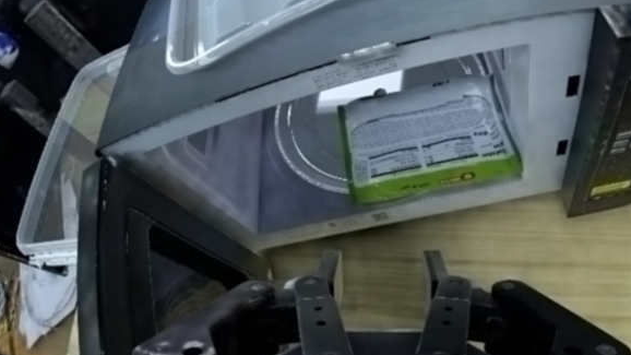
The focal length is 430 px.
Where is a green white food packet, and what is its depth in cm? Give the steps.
Location: (440, 139)
Opposite edges: (343, 155), (504, 121)
Span in the image = √((504 − 343)² + (155 − 121)²) = 165 px
True span ≈ 15.5 cm
Distance = focal length × true span ÷ span in the image = 430 × 15.5 ÷ 165 = 40.4 cm
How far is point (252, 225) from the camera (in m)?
0.435
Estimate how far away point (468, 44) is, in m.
0.224
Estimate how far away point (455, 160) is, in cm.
37.0
